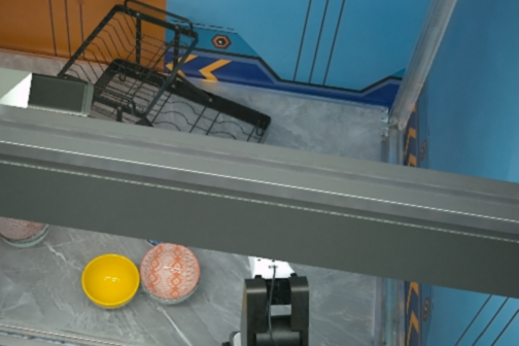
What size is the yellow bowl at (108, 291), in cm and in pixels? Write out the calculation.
Physical size ≈ 11.3 cm
Opposite edges: (91, 300), (130, 261)
Apparent size = √((130 - 91)² + (300 - 261)²) = 55 px
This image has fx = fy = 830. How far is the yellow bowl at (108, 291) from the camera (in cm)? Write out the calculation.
Depth = focal length · physical size / apparent size = 830 · 11.3 / 55 = 170.5 cm
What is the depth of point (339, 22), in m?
1.869
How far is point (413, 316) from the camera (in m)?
1.650
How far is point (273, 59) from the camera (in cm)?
198.7
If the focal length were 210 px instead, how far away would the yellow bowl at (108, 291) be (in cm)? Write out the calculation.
Depth = focal length · physical size / apparent size = 210 · 11.3 / 55 = 43.1 cm
